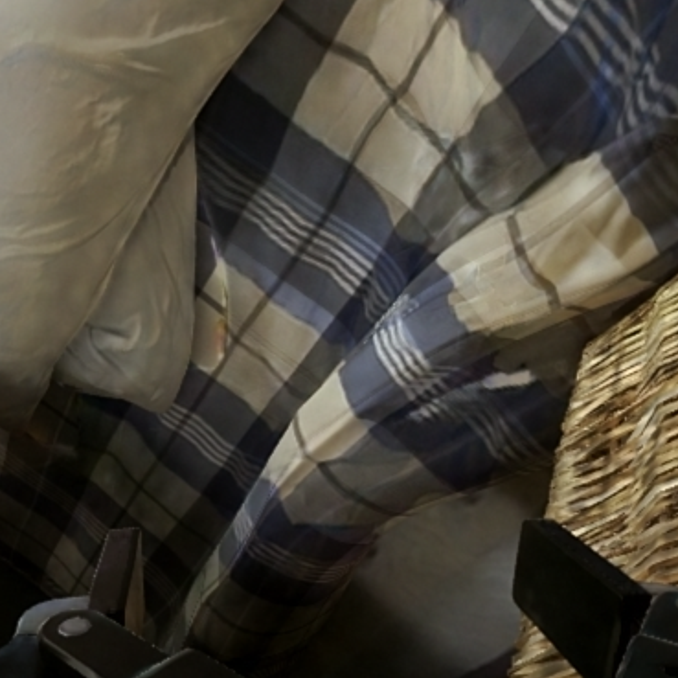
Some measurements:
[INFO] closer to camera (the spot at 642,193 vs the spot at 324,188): spot at 642,193
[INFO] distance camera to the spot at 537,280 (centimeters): 68.8
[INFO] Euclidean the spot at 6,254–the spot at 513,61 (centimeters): 50.3
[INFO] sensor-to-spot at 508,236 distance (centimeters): 68.4
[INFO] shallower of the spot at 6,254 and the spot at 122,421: spot at 6,254
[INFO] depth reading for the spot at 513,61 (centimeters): 66.0
